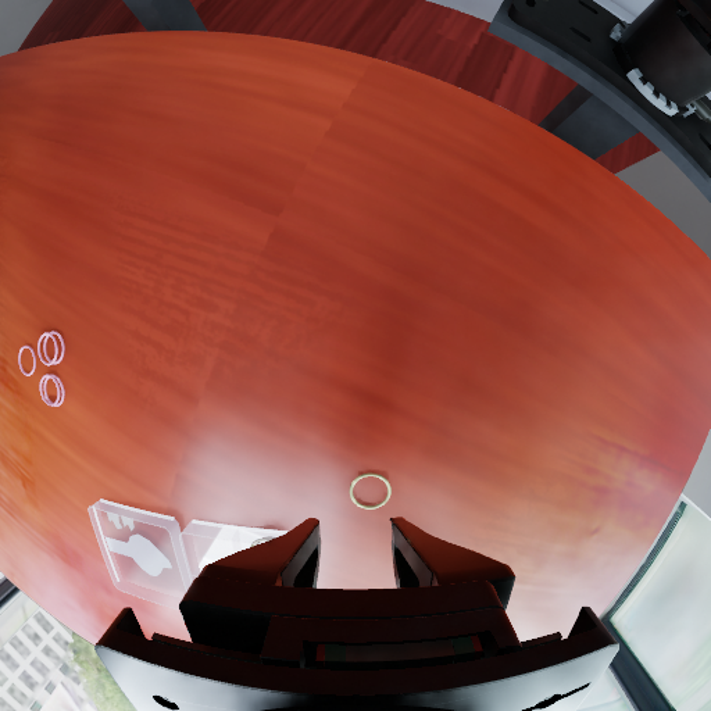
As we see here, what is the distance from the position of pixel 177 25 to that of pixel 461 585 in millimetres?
520

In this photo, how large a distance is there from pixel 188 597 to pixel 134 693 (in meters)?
0.028

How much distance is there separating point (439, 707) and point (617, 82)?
0.279 m

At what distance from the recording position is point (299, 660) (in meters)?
0.044

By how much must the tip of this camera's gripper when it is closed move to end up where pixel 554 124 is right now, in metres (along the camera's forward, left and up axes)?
(0.083, -0.167, 0.269)

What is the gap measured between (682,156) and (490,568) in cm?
26.3

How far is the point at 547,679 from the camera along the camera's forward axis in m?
0.038

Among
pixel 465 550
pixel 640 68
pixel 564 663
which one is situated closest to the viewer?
pixel 564 663

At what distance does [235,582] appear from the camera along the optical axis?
0.063m

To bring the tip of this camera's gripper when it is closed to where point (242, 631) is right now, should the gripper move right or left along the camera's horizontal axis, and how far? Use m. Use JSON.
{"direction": "left", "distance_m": 0.024}

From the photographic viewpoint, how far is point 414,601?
59 millimetres

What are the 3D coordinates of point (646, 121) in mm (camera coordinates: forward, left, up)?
(134, -180, 145)

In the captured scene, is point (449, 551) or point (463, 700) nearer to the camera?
point (463, 700)

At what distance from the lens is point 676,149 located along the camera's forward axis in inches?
5.28

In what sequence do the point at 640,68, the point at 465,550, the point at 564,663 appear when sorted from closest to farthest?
the point at 564,663 → the point at 465,550 → the point at 640,68

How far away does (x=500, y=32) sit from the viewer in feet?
0.449

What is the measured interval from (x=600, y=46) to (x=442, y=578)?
27.2 cm

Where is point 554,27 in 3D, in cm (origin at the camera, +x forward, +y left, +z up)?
(11.9, -11.4, 18.8)

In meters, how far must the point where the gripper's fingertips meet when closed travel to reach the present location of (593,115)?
0.306

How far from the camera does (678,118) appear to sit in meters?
0.122

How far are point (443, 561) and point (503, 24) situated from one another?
25.5cm

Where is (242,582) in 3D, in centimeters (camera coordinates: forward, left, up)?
(6.3, 2.4, -4.9)

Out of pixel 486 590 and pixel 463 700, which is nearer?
pixel 463 700

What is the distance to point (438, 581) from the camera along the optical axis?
68 millimetres

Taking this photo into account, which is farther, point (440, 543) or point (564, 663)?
point (440, 543)

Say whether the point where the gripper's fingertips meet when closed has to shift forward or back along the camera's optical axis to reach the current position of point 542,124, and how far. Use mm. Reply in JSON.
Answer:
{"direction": "forward", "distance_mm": 120}

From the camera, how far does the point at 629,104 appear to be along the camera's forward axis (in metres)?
0.132
